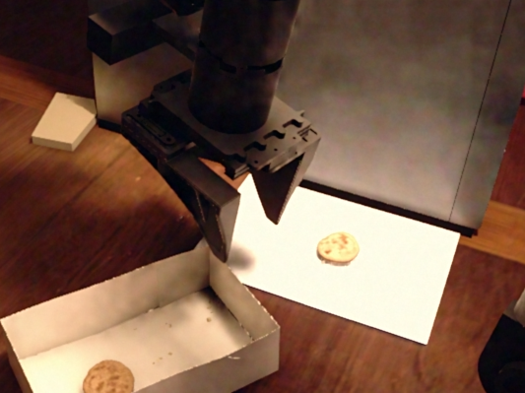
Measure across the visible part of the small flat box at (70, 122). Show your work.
Actual span: about 5.4 cm
Opposite edges: (42, 117), (92, 127)
Span in pixels = sqrt((92 - 42)^2 + (127 - 117)^2) = 51 px
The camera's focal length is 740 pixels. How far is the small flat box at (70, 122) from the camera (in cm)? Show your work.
Distance from the camera = focal length * actual span / span in pixels = 740 * 5.4 / 51 = 78.4 cm
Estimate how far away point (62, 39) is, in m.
0.961
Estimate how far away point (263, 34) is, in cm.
43.8
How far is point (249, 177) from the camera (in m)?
0.740
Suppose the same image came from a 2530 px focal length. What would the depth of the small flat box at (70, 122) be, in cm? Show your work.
Distance from the camera = focal length * actual span / span in pixels = 2530 * 5.4 / 51 = 267.9 cm
